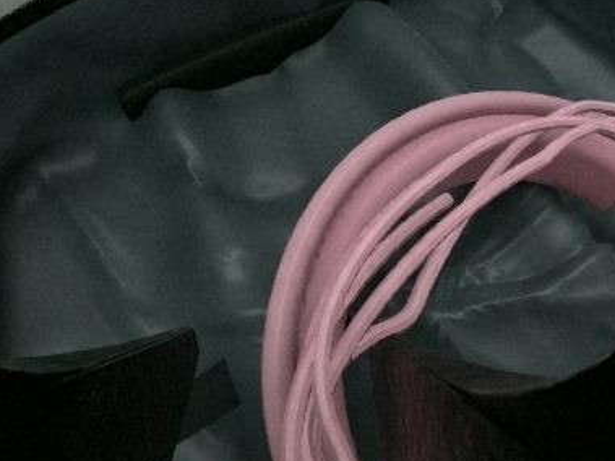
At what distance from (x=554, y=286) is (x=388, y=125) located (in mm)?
88

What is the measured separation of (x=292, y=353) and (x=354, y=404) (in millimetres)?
53

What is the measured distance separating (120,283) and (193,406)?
0.239 ft

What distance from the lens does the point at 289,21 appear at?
0.23m

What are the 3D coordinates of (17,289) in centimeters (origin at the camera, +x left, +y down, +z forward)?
(14.7, 3.5, 18.7)

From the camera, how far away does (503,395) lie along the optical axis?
4.3cm

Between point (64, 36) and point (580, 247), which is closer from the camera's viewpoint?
point (580, 247)

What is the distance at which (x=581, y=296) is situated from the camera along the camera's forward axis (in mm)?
137

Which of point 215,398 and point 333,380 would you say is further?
point 215,398

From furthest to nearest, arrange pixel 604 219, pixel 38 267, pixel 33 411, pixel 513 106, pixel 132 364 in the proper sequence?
1. pixel 38 267
2. pixel 604 219
3. pixel 513 106
4. pixel 132 364
5. pixel 33 411

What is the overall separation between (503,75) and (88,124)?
0.801 ft

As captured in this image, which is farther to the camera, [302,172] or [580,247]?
[302,172]

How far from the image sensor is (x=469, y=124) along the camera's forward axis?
0.426 ft

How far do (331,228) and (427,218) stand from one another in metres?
0.03

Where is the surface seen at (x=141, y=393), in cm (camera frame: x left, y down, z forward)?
(3.4, 3.5, 8.3)

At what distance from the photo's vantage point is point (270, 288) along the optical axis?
164mm

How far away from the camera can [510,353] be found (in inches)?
5.83

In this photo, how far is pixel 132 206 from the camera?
0.692 feet

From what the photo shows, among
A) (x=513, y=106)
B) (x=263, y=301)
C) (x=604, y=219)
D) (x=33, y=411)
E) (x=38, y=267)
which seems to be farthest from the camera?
(x=38, y=267)

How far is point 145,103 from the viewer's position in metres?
0.22

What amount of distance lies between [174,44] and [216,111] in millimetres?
45

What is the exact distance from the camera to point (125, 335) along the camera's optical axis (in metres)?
0.18

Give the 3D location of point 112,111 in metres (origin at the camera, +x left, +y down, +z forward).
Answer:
(0.114, -0.067, 0.229)
